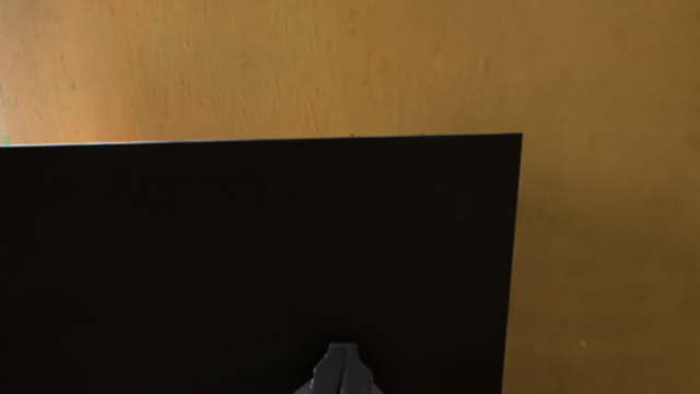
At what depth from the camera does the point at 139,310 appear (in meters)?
0.105

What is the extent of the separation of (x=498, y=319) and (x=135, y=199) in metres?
0.107

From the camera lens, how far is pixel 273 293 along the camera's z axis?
4.49 inches

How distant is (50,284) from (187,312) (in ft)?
0.097

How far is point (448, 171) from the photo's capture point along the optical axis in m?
0.124

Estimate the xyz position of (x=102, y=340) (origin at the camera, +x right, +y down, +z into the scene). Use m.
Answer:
(-0.057, 0.033, 0.103)

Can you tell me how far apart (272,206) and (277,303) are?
0.025m

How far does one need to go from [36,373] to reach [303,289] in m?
0.062

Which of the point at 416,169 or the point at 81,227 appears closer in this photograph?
the point at 81,227

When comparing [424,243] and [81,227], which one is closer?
[81,227]

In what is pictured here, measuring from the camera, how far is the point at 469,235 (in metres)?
0.129

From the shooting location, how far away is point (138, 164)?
3.93 inches

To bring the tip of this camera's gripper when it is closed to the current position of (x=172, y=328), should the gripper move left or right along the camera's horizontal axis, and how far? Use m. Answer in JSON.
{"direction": "left", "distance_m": 0.039}

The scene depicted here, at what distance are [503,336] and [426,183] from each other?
57 millimetres

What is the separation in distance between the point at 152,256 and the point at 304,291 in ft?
0.124

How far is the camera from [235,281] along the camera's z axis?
110 mm

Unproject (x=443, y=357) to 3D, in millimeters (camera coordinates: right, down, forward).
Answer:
(28, 48, 133)

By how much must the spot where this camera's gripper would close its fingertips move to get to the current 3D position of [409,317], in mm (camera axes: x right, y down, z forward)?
(21, -11, 7)

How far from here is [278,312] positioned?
11.5 cm

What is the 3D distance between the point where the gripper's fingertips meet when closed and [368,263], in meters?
0.029

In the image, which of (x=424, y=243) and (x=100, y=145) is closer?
(x=100, y=145)

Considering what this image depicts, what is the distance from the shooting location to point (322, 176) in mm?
113

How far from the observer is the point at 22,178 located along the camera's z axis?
93 millimetres

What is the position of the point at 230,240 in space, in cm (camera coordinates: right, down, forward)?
(-2.9, 1.1, 10.8)
